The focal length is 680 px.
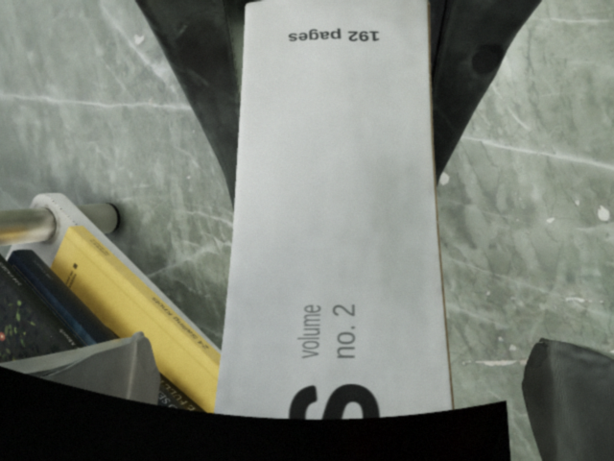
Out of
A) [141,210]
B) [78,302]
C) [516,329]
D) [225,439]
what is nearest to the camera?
[225,439]

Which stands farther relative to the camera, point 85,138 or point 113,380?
point 85,138

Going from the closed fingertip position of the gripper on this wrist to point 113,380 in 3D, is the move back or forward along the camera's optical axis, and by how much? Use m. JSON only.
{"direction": "back", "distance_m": 0.023}

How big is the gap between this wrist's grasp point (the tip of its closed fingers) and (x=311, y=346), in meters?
0.014

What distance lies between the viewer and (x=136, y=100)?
54.1 cm

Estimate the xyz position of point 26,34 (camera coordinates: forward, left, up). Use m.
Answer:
(0.592, 0.242, 0.169)

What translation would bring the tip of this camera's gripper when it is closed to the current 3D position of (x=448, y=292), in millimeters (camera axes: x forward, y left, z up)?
(304, -83, -20)

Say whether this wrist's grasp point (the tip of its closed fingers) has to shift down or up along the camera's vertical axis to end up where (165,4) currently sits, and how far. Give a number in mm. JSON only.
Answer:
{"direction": "up", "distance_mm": 69}

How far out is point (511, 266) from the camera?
41.3 cm

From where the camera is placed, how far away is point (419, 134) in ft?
0.431

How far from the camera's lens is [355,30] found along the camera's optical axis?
14.0 cm

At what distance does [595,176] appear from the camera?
0.386 meters

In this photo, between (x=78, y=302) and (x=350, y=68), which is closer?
(x=350, y=68)

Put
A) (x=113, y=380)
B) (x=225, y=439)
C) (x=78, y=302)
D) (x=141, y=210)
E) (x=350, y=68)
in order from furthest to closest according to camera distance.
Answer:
1. (x=141, y=210)
2. (x=78, y=302)
3. (x=350, y=68)
4. (x=113, y=380)
5. (x=225, y=439)

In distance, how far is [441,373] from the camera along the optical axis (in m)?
0.115

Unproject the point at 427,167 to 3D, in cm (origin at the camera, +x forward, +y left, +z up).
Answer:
(12.9, -2.3, 1.2)

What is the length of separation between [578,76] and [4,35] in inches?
18.95

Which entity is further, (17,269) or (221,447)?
(17,269)

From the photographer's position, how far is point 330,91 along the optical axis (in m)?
0.135

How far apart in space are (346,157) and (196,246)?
1.335ft

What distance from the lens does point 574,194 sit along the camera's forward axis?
39.2 centimetres

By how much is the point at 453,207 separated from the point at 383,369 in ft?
1.064

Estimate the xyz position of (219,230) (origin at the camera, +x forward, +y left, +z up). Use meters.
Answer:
(0.514, 0.066, 0.000)

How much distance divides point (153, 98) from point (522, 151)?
283mm

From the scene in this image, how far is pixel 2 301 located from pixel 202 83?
31.7cm

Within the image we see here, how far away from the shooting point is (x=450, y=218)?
0.428 m
